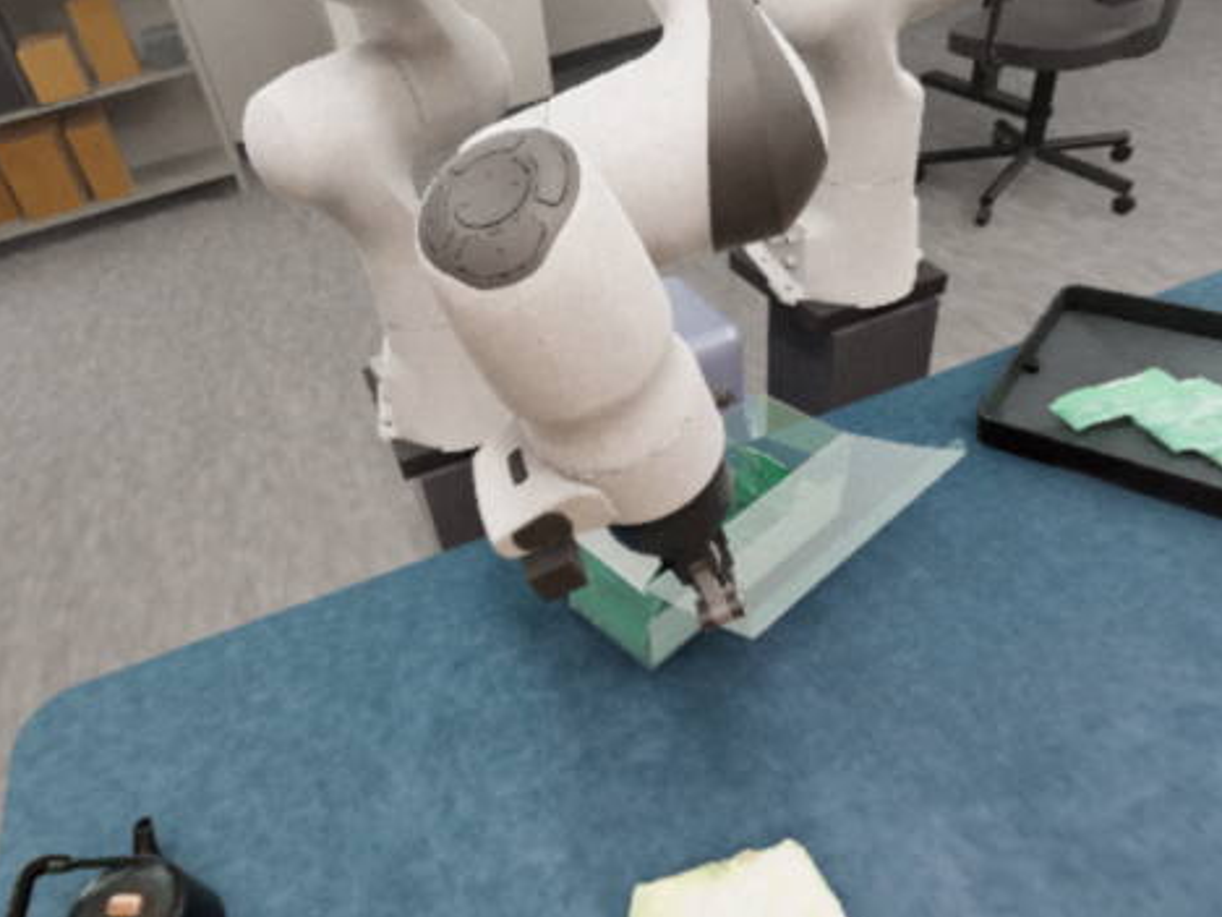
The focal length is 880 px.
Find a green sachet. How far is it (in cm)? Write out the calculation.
Pixel: (1074, 411)
Edges: (1059, 415), (1178, 381)
Apparent span = sqrt((1178 - 1059)^2 + (415 - 381)^2) = 124 px
True span: about 11.6 cm
Depth = focal length * true span / apparent span = 880 * 11.6 / 124 = 82.3 cm
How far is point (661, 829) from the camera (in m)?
0.593
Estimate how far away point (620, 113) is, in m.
0.382
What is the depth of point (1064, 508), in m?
0.751
